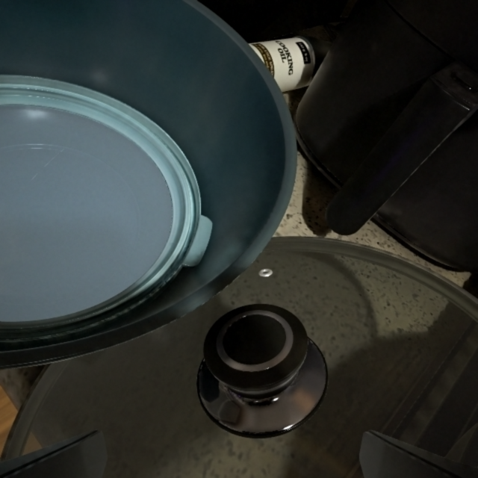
(1) How far sideways, vertically and forward or back is point <63, 69> from the tool tip? Roughly is fine.
Solution: 0.14m left; 0.07m up; 0.28m forward
(2) Sideways and up-down adjustment to point the claw at point <106, 87>? Roughly is fine.
Solution: 0.11m left; 0.06m up
(3) Lateral offset, tool tip to point <123, 93>? Roughly is fine.
Solution: 0.09m left
(4) Tool tip moves 0.1m along its heading. Still short of point <106, 87> afterwards? Write 1 for yes and 0 for no.
Solution: 1
